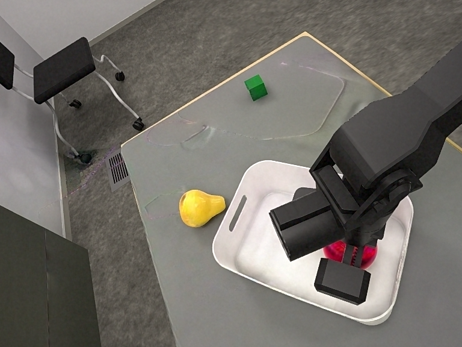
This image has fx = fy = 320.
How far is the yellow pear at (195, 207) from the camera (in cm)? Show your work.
Real span ~ 7.8 cm
Edge pixels: (181, 218), (213, 195)
Span in pixels = sqrt((213 - 181)**2 + (218 - 195)**2) = 39 px
Distance from the camera = focal length * real span / span in pixels = 320 * 7.8 / 39 = 64.0 cm
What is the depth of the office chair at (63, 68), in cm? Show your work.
Real span ~ 53.8 cm
Edge pixels: (33, 101), (88, 41)
Span in pixels = sqrt((88 - 33)**2 + (101 - 41)**2) = 81 px
Distance from the camera = focal length * real span / span in pixels = 320 * 53.8 / 81 = 212.5 cm
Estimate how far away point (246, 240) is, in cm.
62.6
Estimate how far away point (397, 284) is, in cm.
42.5
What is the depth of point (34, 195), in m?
1.803
